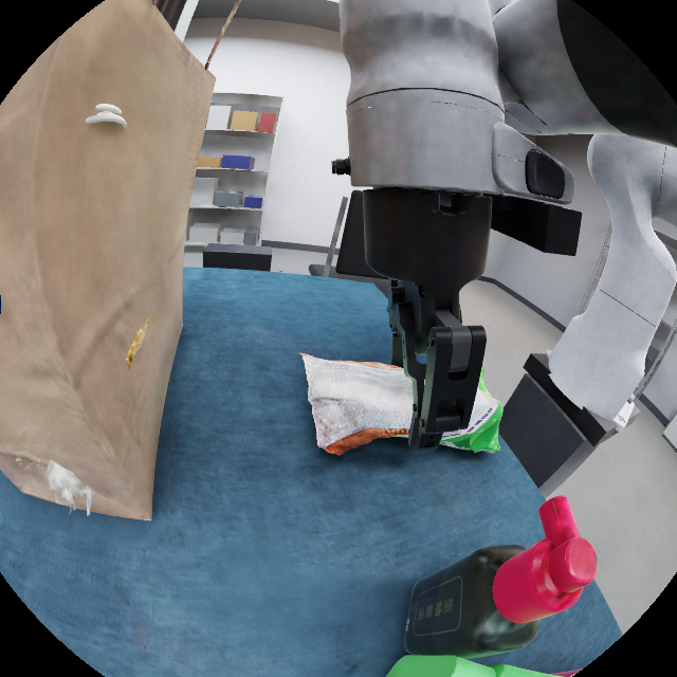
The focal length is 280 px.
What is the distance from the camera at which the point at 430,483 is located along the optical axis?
0.180 meters

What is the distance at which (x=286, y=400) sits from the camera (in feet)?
0.751

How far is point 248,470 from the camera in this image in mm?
165

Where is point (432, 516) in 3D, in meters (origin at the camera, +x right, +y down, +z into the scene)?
(0.062, 0.119, 0.156)

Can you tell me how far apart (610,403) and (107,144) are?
1.645 ft

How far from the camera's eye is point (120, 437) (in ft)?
0.326

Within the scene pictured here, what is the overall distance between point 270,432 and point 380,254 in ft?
0.474

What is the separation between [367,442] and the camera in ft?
0.650

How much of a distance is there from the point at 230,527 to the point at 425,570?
0.383ft

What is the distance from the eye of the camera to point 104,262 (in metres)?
0.093

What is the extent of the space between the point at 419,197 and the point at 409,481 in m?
0.179

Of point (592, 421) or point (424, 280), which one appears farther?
point (592, 421)

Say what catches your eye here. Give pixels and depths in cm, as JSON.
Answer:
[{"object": "black bottle", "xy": [469, 622], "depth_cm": 5.4}]

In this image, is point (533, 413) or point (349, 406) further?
point (533, 413)

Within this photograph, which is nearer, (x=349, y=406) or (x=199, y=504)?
(x=199, y=504)

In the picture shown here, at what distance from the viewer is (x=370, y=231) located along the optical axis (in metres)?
0.143

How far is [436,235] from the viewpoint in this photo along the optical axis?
120mm

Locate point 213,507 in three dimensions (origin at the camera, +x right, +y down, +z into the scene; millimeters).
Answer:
(-74, 100, 135)
